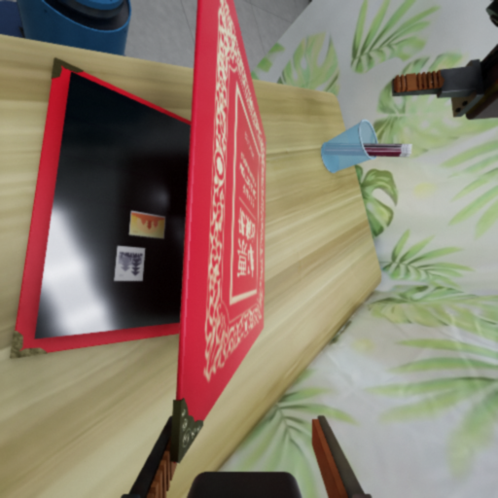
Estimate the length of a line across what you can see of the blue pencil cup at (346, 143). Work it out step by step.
Physical size: about 7.9 cm
Edges: (343, 132), (354, 164)
Size in pixels = sqrt((354 - 343)^2 + (164 - 132)^2) = 34 px
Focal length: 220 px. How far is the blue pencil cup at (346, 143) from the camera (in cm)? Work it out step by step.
Distance = focal length * physical size / size in pixels = 220 * 7.9 / 34 = 51.1 cm
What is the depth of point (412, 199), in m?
0.61
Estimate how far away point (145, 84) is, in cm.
30.6
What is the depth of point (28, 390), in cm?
21.3
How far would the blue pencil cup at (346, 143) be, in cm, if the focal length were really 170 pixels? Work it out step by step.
Distance = focal length * physical size / size in pixels = 170 * 7.9 / 34 = 39.5 cm
